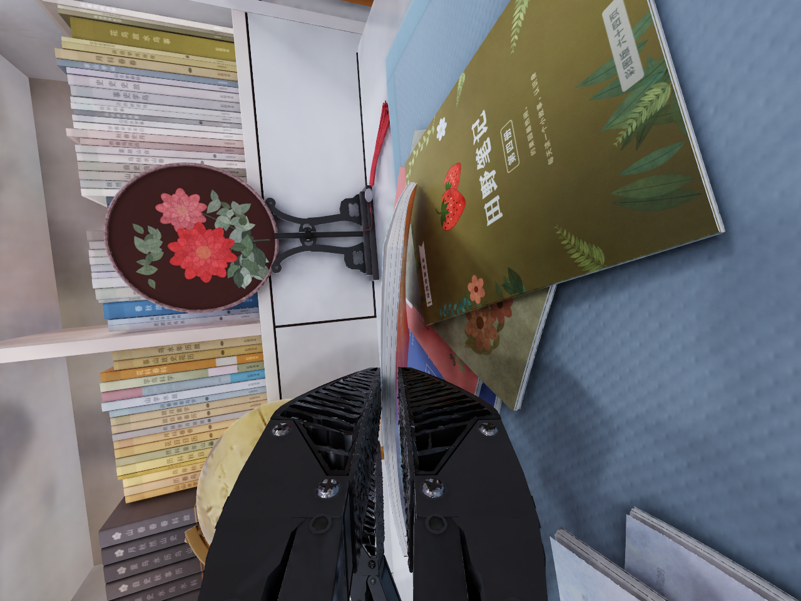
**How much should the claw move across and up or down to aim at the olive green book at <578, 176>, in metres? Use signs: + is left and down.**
[-0.086, -0.083]

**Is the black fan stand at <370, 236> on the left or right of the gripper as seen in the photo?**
left

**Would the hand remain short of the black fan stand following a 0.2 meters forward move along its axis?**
Yep.

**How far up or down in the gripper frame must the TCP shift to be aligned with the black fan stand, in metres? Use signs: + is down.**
-0.025

